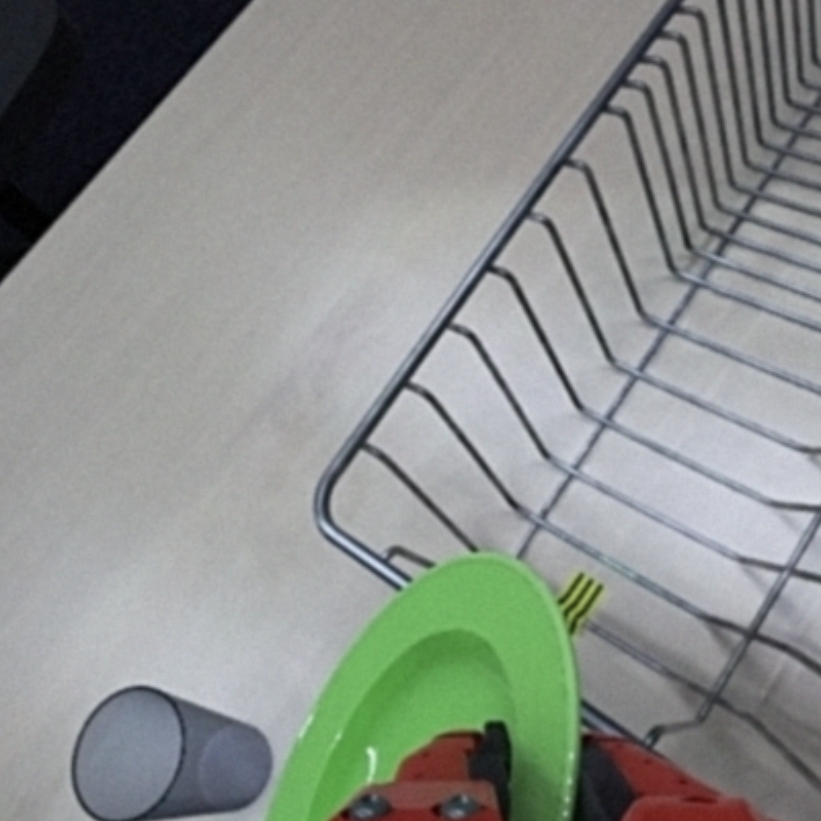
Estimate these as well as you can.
the transparent cup @ (142,737) range from camera (meters)	0.310
the metal dish rack @ (450,310) range from camera (meters)	0.275
the transparent cup @ (142,737) aperture needed (meters)	0.043
the transparent cup @ (142,737) length estimate (meters)	0.074
